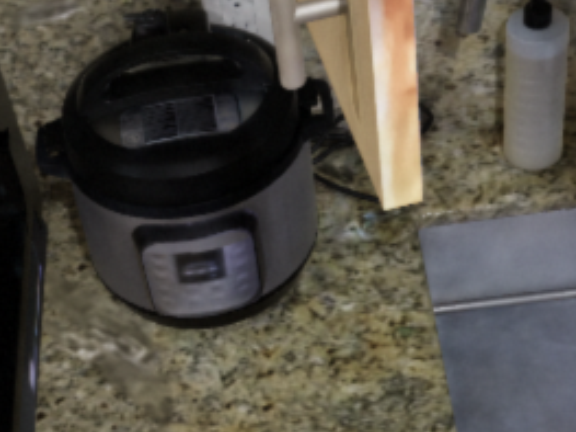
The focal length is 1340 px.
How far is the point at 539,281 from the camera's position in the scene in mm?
1525

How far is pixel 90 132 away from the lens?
48.10 inches

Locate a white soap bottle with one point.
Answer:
(539, 143)

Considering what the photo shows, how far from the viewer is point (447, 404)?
49.62 inches

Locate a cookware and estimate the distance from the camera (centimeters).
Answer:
(119, 130), 122.2 centimeters

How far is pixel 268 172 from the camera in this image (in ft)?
4.009

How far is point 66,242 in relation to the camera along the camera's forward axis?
4.783 ft

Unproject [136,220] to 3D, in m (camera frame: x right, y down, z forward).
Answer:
(-0.139, 0.004, 1.223)

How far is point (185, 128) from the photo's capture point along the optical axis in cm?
121.3

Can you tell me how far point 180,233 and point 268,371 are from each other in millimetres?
182

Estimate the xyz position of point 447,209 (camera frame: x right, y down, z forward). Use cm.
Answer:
(16.9, -0.7, 143.5)

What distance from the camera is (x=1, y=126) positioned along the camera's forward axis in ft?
4.370

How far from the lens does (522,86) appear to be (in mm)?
1380

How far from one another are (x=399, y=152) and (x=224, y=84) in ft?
2.145
